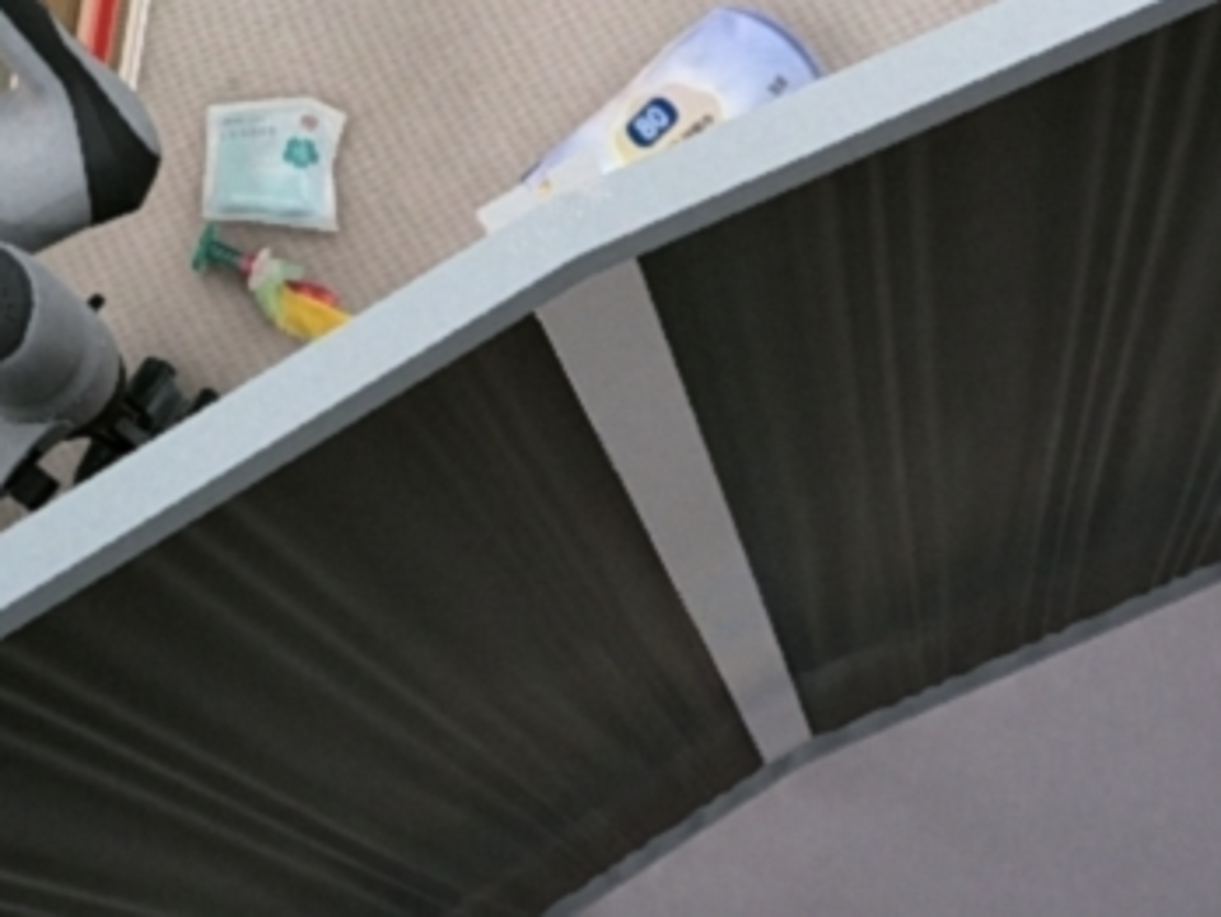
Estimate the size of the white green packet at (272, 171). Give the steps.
Physical span ≈ 9.2 cm
Edge pixels: (269, 223), (277, 98)
Apparent span = √((277 − 269)² + (223 − 98)²) = 125 px
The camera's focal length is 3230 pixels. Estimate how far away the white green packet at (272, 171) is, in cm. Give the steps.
Distance = focal length × physical span ÷ apparent span = 3230 × 9.2 ÷ 125 = 237.7 cm
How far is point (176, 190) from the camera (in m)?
2.303
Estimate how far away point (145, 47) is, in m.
2.337
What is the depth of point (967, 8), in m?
2.297
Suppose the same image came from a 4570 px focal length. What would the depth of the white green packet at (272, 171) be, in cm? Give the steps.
Distance = focal length × physical span ÷ apparent span = 4570 × 9.2 ÷ 125 = 336.4 cm
